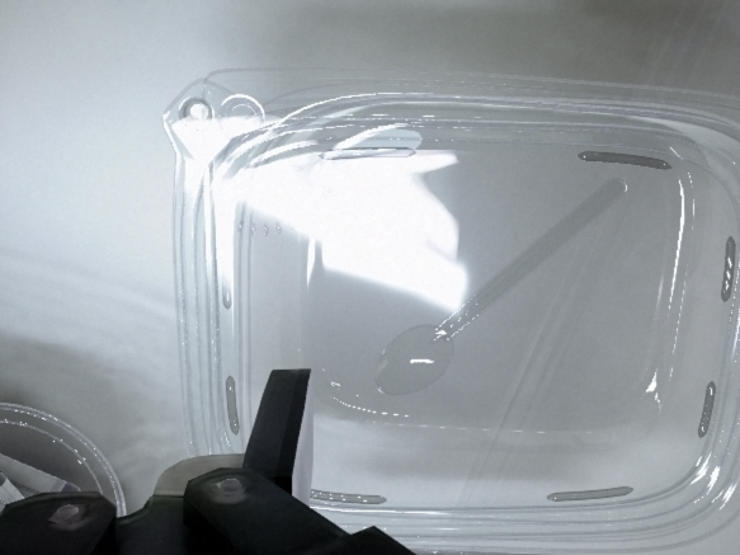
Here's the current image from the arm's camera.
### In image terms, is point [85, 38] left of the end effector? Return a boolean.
true

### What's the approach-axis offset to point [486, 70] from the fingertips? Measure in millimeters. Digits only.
160

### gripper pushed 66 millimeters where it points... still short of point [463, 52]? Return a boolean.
true

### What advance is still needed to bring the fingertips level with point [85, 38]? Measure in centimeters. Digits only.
16.0

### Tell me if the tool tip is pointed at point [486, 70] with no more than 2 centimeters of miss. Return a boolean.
false

